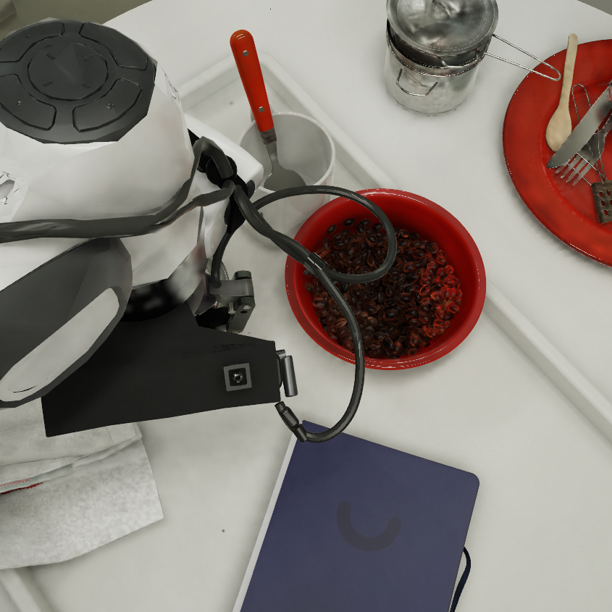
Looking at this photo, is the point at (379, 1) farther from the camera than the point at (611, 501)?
yes
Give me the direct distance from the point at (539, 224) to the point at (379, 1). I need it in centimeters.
29.7 cm
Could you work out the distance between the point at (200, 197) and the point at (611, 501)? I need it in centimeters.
44.1 cm
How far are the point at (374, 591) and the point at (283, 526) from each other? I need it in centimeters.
8.1 cm
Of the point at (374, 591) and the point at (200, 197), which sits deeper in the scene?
the point at (374, 591)
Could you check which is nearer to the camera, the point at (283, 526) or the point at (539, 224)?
the point at (283, 526)
